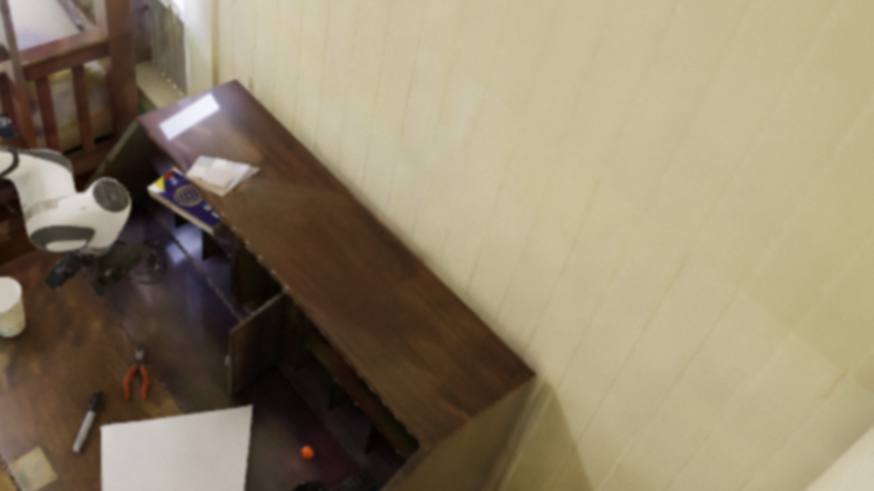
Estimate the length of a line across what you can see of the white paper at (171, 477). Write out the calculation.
Physical size ≈ 27.0 cm
Endpoints: (102, 479), (245, 476)
Size in the image = sqrt((245 - 102)^2 + (479 - 476)^2) = 143 px
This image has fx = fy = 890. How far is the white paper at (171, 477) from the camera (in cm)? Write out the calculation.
Distance = focal length * physical size / size in the image = 890 * 27.0 / 143 = 168.0 cm
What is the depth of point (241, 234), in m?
1.794
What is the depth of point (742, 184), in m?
1.150
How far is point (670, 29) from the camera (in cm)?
114.0
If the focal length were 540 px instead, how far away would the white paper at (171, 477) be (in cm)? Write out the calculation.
Distance = focal length * physical size / size in the image = 540 * 27.0 / 143 = 102.0 cm
